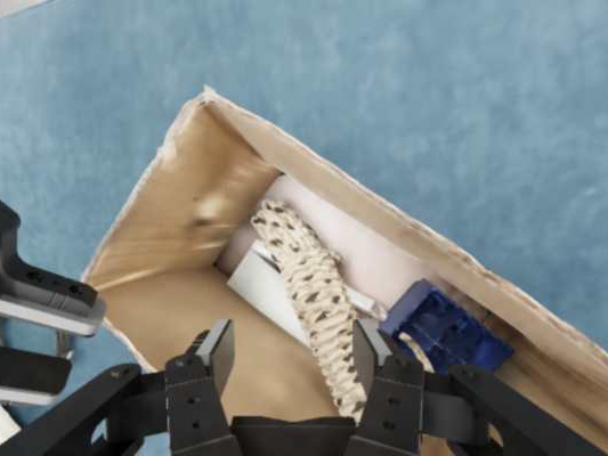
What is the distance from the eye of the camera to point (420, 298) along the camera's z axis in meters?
0.23

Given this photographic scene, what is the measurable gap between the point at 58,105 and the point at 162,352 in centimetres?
35.2

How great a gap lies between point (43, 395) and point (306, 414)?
0.14m

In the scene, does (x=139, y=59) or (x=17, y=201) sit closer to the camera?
(x=139, y=59)

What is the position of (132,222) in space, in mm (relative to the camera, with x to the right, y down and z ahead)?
(-95, -3, 169)

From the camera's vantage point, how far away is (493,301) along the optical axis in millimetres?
162

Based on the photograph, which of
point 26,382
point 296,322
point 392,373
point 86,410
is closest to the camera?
point 86,410

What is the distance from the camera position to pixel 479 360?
0.776 feet

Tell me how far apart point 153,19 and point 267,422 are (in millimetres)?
402

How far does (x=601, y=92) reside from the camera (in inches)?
10.27

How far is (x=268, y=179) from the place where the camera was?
28.8cm

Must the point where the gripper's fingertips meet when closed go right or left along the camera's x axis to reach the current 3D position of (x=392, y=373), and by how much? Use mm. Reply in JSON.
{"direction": "right", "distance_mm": 32}

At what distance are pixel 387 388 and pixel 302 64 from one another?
29.6 centimetres

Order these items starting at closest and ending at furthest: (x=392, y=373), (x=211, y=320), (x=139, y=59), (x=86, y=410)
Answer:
(x=86, y=410), (x=392, y=373), (x=211, y=320), (x=139, y=59)

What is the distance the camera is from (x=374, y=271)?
28.7 centimetres

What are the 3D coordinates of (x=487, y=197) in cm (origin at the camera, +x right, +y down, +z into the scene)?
(15.3, -2.5, 27.6)

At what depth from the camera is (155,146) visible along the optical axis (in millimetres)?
332

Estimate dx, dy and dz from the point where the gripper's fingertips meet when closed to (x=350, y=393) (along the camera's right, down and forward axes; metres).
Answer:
(0.035, 0.055, 0.060)

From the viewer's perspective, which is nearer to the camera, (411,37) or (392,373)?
(392,373)

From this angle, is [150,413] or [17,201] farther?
[17,201]

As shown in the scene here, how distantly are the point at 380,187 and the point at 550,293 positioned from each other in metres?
0.16

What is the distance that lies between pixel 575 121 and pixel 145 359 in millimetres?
349

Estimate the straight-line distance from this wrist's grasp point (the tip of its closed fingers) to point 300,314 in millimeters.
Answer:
87

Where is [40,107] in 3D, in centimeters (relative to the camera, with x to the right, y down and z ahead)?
(-31.6, -14.4, 36.0)

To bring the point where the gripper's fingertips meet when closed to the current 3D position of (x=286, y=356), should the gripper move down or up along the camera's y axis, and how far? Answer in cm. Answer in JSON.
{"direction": "down", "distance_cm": 4.8}

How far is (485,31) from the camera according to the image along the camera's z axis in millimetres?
275

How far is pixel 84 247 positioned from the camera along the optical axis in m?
0.35
